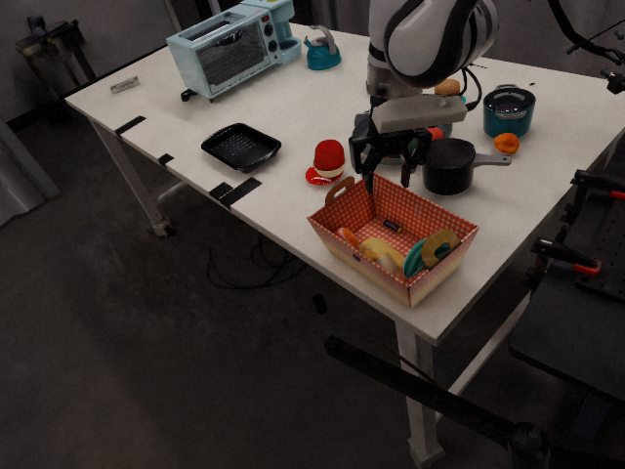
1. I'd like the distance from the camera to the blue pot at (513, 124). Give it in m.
1.04
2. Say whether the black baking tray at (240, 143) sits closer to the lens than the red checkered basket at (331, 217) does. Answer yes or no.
no
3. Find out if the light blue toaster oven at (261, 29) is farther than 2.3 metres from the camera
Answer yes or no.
no
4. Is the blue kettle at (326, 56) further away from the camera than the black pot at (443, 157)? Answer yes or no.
yes
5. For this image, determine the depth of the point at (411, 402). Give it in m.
1.05
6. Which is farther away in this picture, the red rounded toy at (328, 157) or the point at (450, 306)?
red rounded toy at (328, 157)
